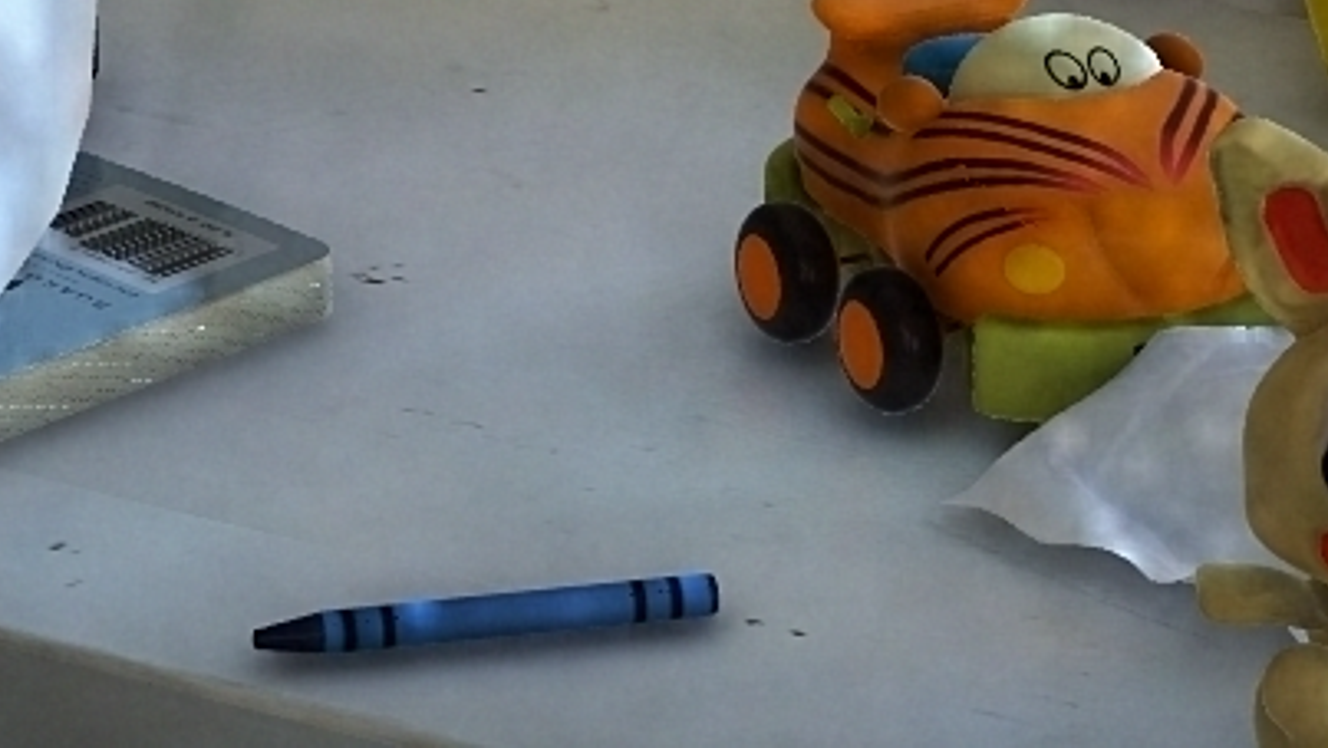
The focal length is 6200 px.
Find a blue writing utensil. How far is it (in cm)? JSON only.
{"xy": [420, 624], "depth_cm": 111.6}
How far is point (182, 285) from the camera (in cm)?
125.7
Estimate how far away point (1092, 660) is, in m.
1.11
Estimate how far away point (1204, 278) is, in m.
1.21
